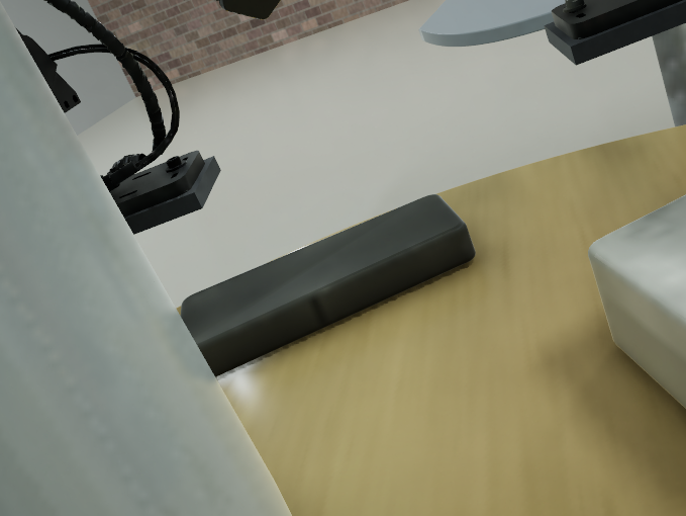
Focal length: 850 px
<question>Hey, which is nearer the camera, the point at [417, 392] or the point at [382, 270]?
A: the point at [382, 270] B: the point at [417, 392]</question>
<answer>B: the point at [417, 392]</answer>
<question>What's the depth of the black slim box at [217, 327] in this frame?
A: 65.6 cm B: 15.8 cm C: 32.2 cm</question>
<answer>C: 32.2 cm</answer>
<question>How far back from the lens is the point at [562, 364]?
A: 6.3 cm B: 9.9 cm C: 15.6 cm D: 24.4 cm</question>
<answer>D: 24.4 cm</answer>
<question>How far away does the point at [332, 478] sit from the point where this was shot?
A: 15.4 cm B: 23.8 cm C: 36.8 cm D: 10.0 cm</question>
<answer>B: 23.8 cm</answer>
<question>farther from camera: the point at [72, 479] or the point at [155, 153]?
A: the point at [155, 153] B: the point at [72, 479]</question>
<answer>A: the point at [155, 153]</answer>
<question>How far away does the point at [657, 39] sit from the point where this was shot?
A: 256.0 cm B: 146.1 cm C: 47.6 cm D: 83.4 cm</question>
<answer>B: 146.1 cm</answer>
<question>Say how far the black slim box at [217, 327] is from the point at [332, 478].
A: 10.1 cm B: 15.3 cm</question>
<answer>A: 10.1 cm</answer>
